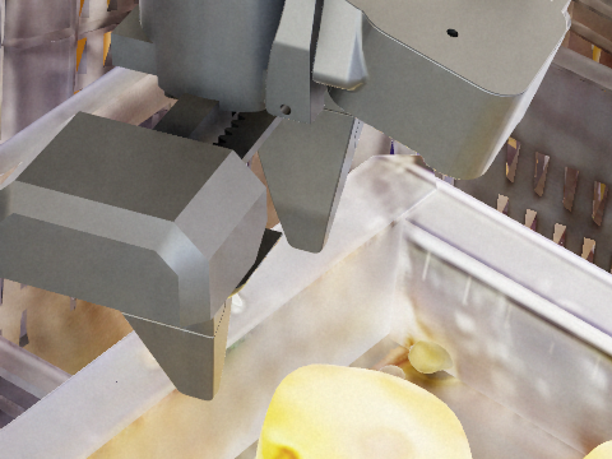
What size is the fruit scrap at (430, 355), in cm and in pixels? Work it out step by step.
Real span ≈ 1.2 cm
Edge pixels: (412, 365), (444, 349)
Span in the image = √((444 - 412)² + (365 - 349)²) = 36 px
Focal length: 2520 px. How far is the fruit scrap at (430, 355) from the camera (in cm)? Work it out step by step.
Depth = focal length × real span / span in the image = 2520 × 1.2 / 36 = 84.0 cm
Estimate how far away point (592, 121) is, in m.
1.242
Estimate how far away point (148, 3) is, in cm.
65.7
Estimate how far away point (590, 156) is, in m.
1.253
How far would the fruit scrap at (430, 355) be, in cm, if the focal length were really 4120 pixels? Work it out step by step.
Depth = focal length × real span / span in the image = 4120 × 1.2 / 36 = 137.3 cm
